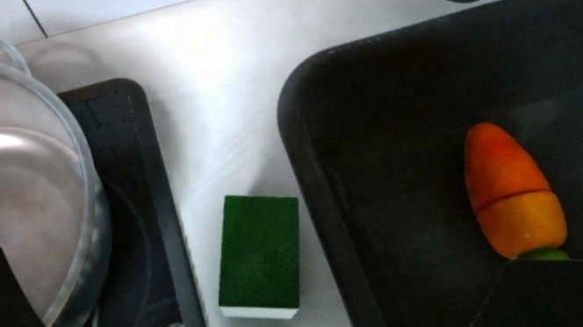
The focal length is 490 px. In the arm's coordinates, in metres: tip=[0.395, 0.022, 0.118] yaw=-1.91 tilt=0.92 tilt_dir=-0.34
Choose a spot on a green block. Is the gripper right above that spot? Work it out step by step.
Green block: at (268, 223)
Going straight down, the gripper lands: below the image
Error right in the image ≈ 0.004 m
Error up in the image ≈ 0.036 m
Image right, in the arm's axes = (cos(yaw), sin(yaw)) = (cos(-1.91), sin(-1.91)) = (-0.333, -0.943)
Image up, in the arm's axes = (-sin(yaw), cos(yaw)) = (0.943, -0.333)
Move = error right × image right + error up × image up = 0.004 × (-0.333, -0.943) + 0.036 × (0.943, -0.333) = (0.033, -0.016) m
Goal = tip + move = (0.395, 0.022) + (0.033, -0.016) = (0.428, 0.006) m
Length of the move = √(0.033² + (-0.016)²) = 0.037 m
Lined up (within 0.02 m)? 0.037 ≥ 0.02, so no
